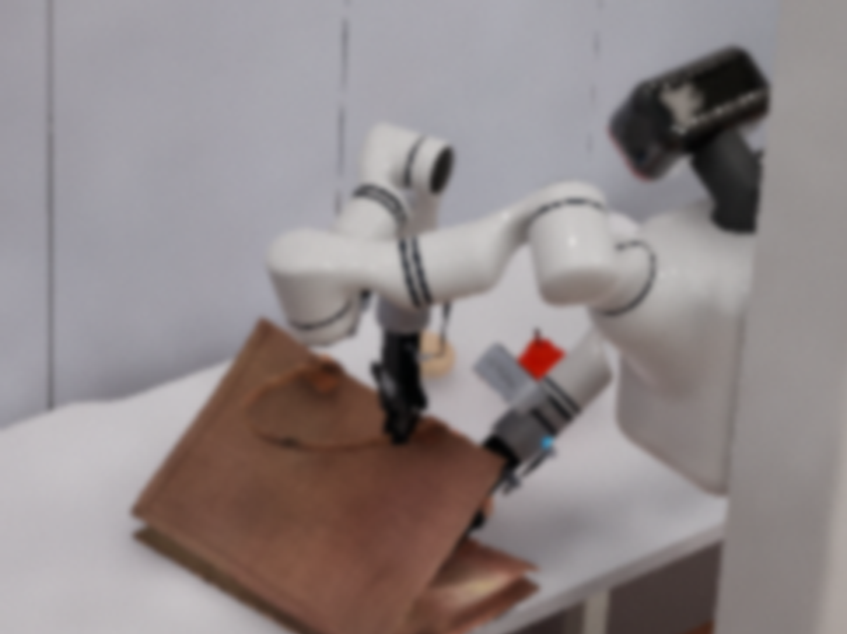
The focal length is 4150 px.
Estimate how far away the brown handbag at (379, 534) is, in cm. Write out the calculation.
True span ~ 39.7 cm
Edge pixels: (192, 422), (506, 611)
Apparent span = sqrt((506 - 192)**2 + (611 - 422)**2) = 366 px
Distance from the camera = focal length * true span / apparent span = 4150 * 39.7 / 366 = 450.2 cm
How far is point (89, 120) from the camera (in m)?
4.524
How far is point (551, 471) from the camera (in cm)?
468.4
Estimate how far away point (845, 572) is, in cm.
416.6
